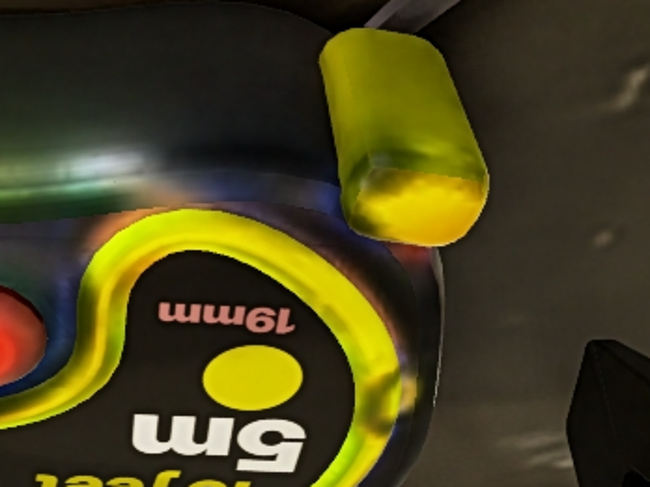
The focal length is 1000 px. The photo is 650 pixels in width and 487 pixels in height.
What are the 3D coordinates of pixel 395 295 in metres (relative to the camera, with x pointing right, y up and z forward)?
(0.007, -0.005, 0.101)

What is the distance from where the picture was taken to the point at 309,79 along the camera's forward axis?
101 mm

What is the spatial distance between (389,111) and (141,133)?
0.076 ft

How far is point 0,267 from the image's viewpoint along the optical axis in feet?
0.303

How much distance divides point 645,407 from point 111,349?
2.07 inches

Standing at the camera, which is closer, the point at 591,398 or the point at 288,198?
the point at 288,198

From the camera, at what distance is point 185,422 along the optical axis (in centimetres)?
11.0

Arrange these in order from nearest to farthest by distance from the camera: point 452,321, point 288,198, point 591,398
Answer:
1. point 288,198
2. point 591,398
3. point 452,321

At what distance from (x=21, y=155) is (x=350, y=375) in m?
0.042

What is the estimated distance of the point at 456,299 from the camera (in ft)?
0.501

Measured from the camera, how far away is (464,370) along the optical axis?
164 millimetres

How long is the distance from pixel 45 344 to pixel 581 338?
0.303ft

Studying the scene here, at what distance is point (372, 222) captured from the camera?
9.2 centimetres

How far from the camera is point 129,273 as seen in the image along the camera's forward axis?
3.66 inches

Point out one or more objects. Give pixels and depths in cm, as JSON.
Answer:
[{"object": "tape measure", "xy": [107, 370], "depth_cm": 10.2}]

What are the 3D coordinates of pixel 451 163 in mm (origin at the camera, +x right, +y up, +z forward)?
(11, 7, 91)

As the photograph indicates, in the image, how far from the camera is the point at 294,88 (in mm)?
99
